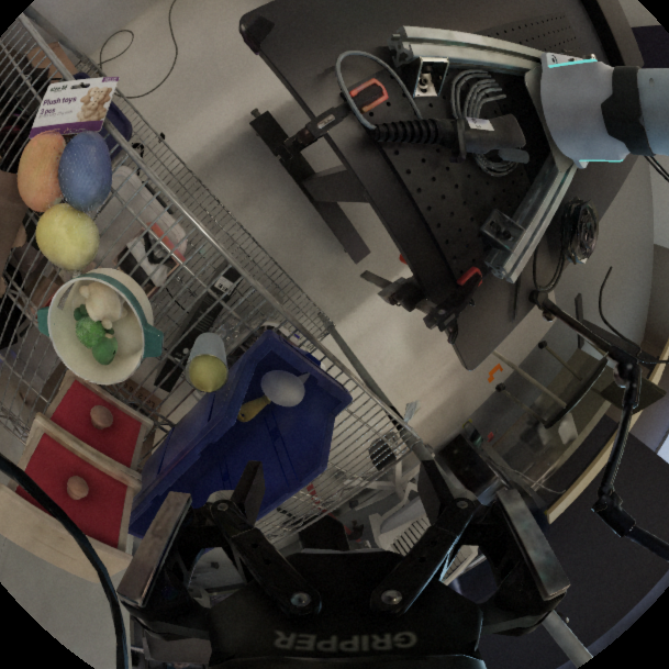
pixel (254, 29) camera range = 172mm.
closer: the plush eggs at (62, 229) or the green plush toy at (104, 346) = The plush eggs.
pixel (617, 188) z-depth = 446mm.
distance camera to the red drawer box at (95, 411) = 275mm.
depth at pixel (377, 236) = 1108mm.
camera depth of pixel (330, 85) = 230mm.
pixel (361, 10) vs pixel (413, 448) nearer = Pixel (361, 10).
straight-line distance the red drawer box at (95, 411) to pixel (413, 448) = 542mm.
